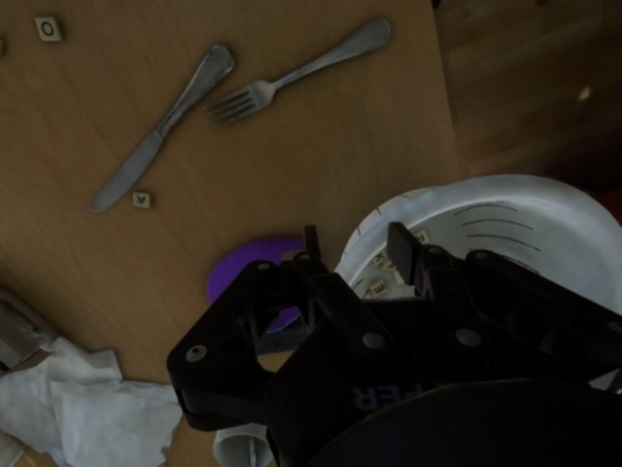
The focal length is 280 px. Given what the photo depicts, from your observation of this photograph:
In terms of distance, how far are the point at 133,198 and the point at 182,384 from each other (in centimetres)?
33.5

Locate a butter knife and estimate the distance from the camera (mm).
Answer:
(122,180), 338 mm

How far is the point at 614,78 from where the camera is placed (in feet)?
3.360

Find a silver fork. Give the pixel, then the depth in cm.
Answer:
(375, 35), 28.9 cm

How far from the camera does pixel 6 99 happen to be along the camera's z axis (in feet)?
0.998

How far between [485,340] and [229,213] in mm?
328

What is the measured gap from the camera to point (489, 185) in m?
0.191

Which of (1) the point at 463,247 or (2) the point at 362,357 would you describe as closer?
(2) the point at 362,357

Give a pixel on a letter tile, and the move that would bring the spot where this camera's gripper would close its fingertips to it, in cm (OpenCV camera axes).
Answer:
[49,34], offset (-28.4, -19.9, 10.5)

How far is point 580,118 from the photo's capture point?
107.1cm

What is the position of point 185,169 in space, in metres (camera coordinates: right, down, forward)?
(-0.151, -0.076, 0.338)

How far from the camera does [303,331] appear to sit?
0.402m

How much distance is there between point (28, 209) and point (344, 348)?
1.490 feet

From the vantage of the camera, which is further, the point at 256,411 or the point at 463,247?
the point at 463,247

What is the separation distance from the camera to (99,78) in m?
0.300

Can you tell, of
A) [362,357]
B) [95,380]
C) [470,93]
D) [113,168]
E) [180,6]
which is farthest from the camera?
[470,93]

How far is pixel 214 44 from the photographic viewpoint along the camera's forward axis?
0.291 meters

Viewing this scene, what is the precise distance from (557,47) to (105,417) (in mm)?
1597

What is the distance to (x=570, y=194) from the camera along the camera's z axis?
0.637 feet

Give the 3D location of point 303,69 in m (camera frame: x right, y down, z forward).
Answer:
(-0.008, -0.170, 0.292)
